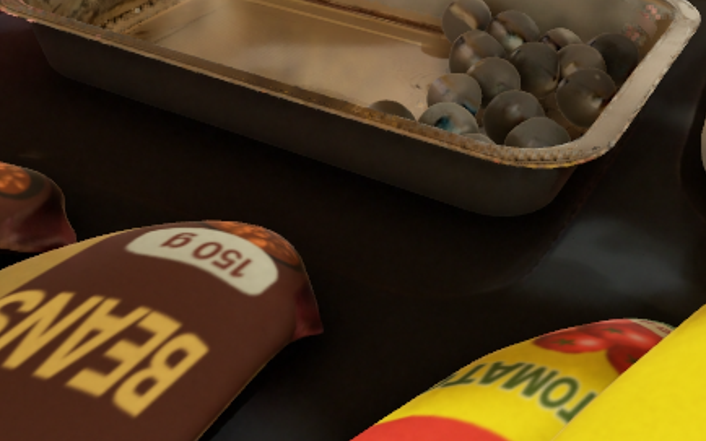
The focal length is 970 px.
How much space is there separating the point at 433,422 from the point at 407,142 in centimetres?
15.0

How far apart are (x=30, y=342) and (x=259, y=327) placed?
0.073 m

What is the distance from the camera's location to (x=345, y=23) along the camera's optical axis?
0.583 metres

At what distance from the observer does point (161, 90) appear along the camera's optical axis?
46.9cm

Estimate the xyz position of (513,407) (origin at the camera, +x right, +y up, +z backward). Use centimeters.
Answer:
(4.7, -5.5, -28.7)

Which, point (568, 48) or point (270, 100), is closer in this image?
point (270, 100)

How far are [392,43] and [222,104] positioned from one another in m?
0.146

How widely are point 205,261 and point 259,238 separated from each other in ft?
0.079

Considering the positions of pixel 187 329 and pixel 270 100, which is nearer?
pixel 187 329

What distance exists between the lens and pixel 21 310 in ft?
1.044

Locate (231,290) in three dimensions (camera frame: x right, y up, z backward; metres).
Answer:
(-0.040, -0.023, -0.321)

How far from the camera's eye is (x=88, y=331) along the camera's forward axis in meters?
0.309

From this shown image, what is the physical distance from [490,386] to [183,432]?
93 mm

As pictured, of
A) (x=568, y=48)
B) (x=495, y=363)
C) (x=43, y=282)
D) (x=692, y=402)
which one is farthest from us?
(x=568, y=48)

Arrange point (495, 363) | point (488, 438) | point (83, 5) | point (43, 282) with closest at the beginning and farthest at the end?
point (488, 438) < point (495, 363) < point (43, 282) < point (83, 5)

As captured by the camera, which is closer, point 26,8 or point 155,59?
point 155,59

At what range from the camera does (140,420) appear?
288mm

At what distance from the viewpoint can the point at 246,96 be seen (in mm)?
440

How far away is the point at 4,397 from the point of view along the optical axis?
0.964 ft

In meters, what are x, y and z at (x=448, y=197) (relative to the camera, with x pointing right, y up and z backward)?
(0.041, 0.010, -0.417)

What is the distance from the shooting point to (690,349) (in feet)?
0.901

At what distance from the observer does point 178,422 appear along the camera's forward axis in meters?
0.290

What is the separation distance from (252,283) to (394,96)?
0.208 meters
